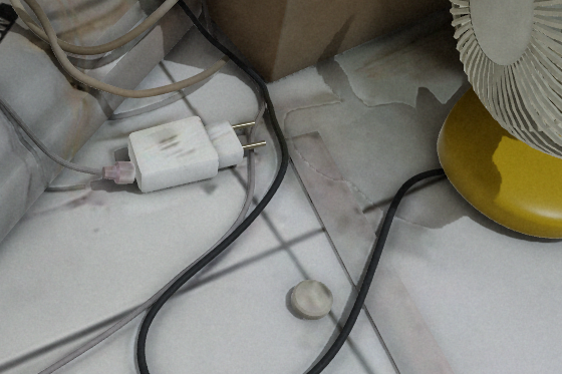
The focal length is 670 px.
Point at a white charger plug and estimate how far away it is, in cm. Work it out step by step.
Position in the image: (165, 158)
Edges: (102, 170), (237, 138)
Apparent size = sqrt((237 - 102)^2 + (170 - 138)^2) = 139 px
Actual size: about 8.9 cm
Distance = focal length * actual size / apparent size = 670 * 8.9 / 139 = 42.9 cm
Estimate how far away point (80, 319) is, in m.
0.37
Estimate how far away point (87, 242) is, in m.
0.40
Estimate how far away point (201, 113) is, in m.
0.46
